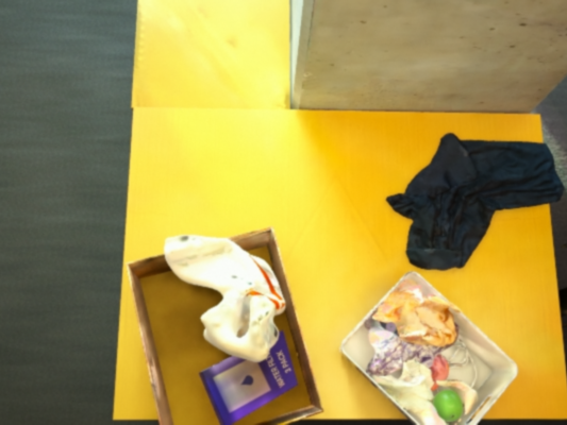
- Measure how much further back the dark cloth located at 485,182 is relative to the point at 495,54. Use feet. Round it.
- Around 1 foot.
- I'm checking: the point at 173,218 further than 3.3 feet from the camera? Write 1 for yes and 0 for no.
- 1
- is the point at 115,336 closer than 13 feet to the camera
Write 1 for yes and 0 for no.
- 1
